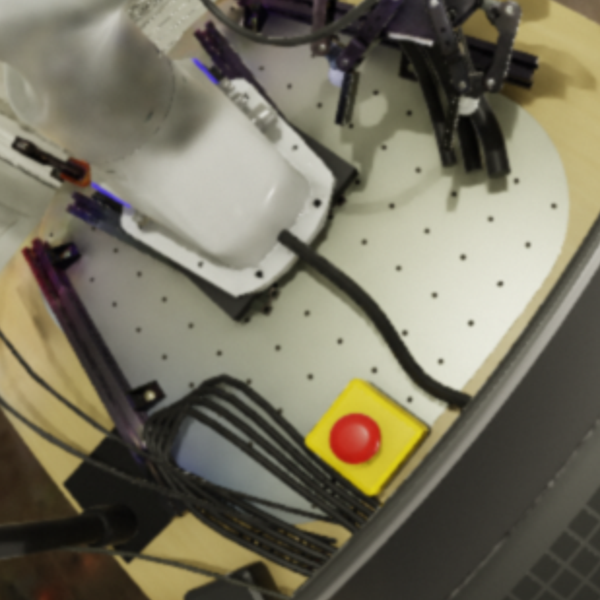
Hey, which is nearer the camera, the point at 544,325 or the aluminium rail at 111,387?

The point at 544,325

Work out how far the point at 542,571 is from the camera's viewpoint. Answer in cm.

44.0 cm

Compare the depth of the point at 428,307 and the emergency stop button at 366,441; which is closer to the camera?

The emergency stop button at 366,441

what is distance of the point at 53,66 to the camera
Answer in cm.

36.2 cm

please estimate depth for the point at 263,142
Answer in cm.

55.3 cm

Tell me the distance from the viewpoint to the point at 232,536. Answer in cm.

57.2 cm

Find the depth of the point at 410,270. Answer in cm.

60.3 cm

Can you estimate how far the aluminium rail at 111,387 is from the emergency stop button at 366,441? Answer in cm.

26.7 cm

